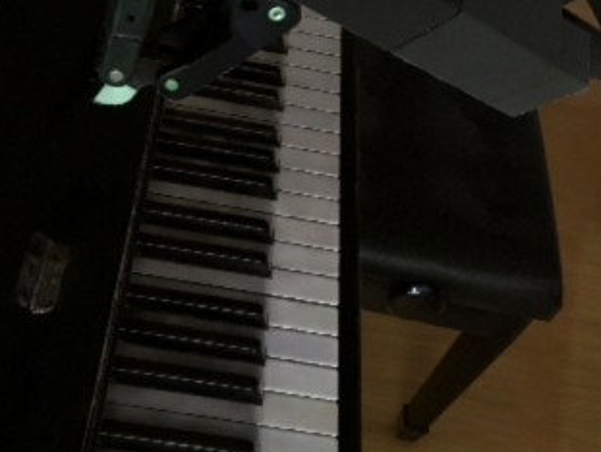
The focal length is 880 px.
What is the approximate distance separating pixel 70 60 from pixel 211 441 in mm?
241

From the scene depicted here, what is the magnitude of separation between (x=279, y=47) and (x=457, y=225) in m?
0.388

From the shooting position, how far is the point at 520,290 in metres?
1.050

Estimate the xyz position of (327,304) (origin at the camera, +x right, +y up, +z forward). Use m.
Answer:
(0.018, -0.053, 0.616)

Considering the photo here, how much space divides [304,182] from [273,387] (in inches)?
6.91

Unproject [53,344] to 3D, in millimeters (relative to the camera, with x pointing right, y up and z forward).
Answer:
(-120, -57, 425)

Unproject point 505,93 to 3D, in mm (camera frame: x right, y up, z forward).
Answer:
(45, 29, 195)

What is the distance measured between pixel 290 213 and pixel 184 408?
176 mm

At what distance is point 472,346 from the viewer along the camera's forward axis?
1.188m

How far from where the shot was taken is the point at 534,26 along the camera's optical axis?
0.181 m

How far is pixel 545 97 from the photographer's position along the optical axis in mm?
194

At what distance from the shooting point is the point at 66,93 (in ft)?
1.026

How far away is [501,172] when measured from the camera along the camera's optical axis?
1.129m

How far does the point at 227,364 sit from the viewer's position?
1.870 ft

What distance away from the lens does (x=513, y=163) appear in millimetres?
1144

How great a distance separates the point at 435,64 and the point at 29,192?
1.055ft

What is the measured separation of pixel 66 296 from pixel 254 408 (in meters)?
0.164

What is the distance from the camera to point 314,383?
0.576 meters
